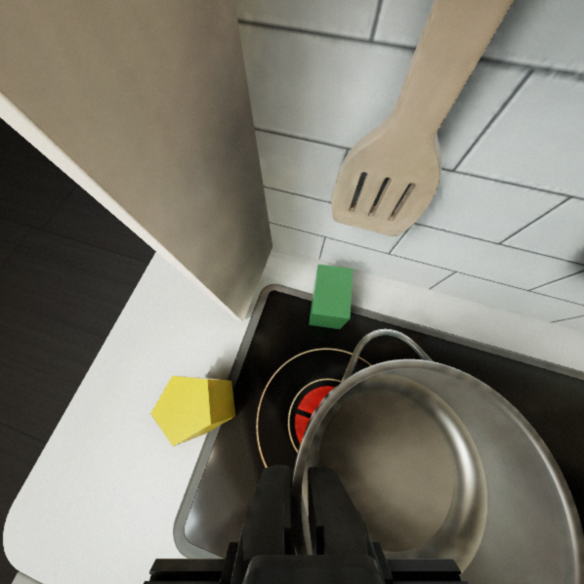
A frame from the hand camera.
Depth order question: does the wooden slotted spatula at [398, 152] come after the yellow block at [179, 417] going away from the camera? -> no
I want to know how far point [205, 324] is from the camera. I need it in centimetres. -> About 20cm from the camera.
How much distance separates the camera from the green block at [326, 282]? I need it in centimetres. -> About 17cm.
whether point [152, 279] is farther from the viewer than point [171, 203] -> yes
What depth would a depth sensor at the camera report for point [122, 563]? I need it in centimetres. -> Roughly 15cm from the viewpoint.
